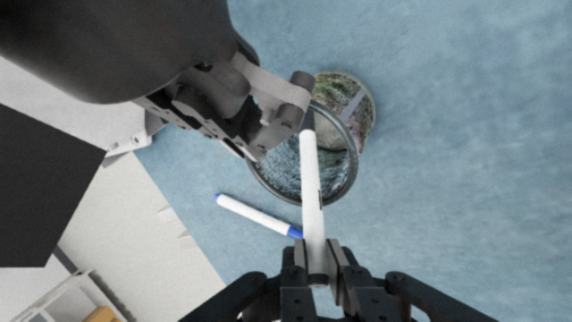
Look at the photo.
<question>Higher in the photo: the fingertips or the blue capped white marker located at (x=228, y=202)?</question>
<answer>The blue capped white marker located at (x=228, y=202)</answer>
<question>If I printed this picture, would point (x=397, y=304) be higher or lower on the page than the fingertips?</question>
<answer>Lower</answer>
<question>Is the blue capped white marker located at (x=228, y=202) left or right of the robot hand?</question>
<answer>Left</answer>
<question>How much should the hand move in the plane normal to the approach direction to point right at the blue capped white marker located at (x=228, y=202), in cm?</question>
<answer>10cm to the left / 3cm down</answer>
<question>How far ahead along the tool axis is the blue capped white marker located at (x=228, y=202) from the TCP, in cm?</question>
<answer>22cm</answer>
